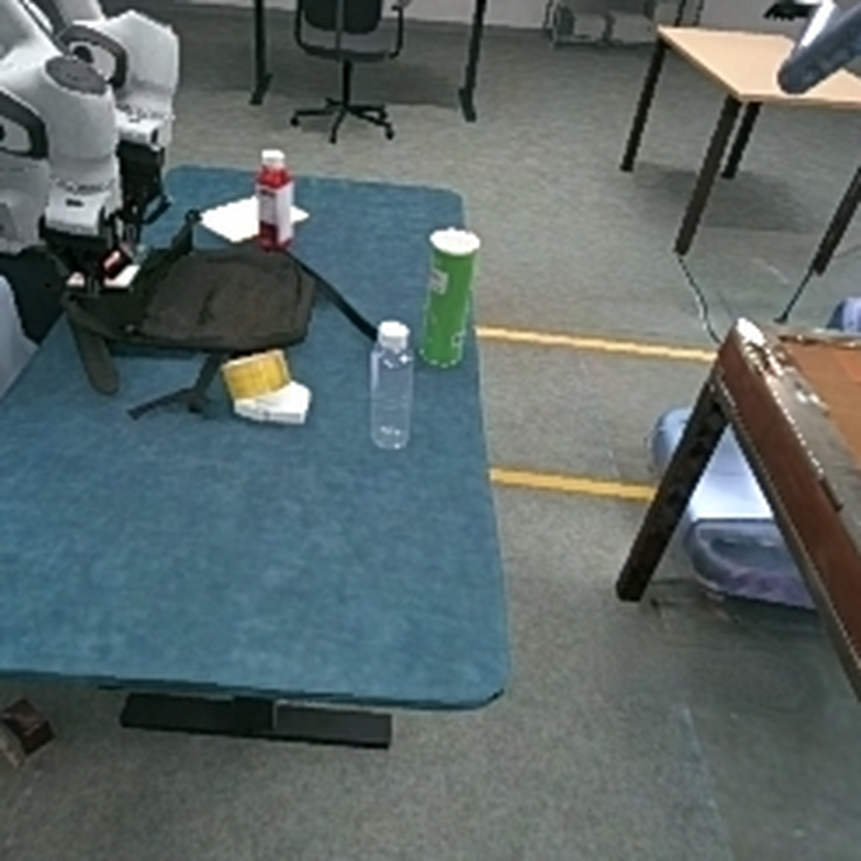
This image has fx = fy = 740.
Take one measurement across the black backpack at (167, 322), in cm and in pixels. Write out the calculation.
True size ≈ 43.8 cm
Edges: (80, 359), (304, 265)
Size in pixels = √((304 − 80)² + (359 − 265)²) = 243 px
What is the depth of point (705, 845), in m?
1.428
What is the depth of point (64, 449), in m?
1.007
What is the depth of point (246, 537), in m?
0.907
